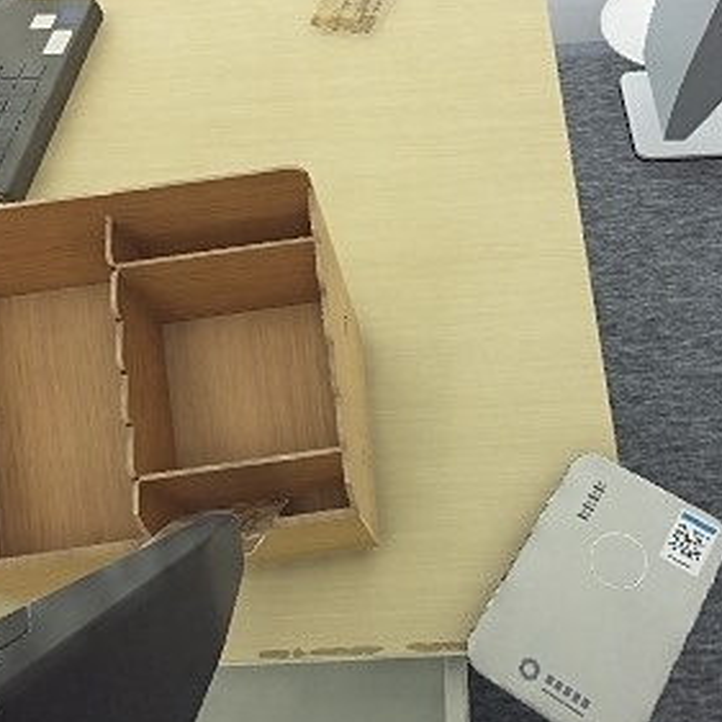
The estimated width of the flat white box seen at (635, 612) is 8.7 cm.
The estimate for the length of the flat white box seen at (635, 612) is 12.2 cm.
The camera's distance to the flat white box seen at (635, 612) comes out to 31.4 cm.
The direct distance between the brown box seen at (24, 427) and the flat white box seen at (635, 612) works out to 31.6 cm.
